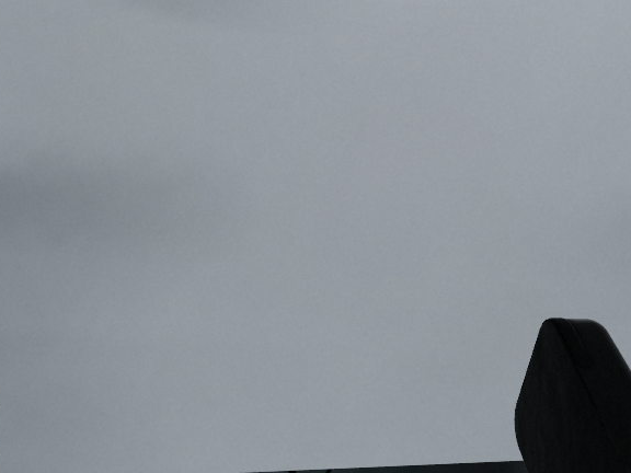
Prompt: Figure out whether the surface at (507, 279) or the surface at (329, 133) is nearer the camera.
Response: The surface at (329, 133).

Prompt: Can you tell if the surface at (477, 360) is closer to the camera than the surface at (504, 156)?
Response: no

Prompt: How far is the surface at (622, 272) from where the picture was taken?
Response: The depth is 0.559 m.

